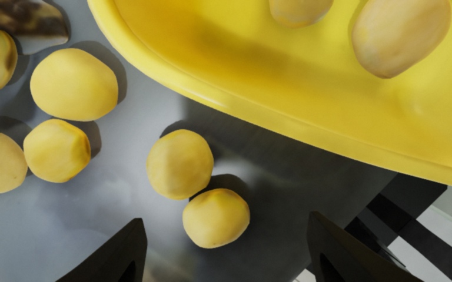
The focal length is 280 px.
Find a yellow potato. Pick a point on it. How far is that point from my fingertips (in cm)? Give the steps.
Where the fingertips would meet: at (226, 226), depth ~ 10.7 cm
Yellow potato: at (218, 215), depth ~ 17.4 cm
Forward = object depth - fingertip depth = 17.4 - 10.7 = 6.7 cm
Right of the fingertips ~ -0.5 cm
Down from the fingertips ~ 1.4 cm
Distance = sqrt(forward**2 + right**2 + down**2) = sqrt(6.7**2 + (-0.5)**2 + 1.4**2) = 6.9 cm
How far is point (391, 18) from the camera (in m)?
0.143
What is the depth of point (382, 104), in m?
0.177
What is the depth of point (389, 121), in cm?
15.7
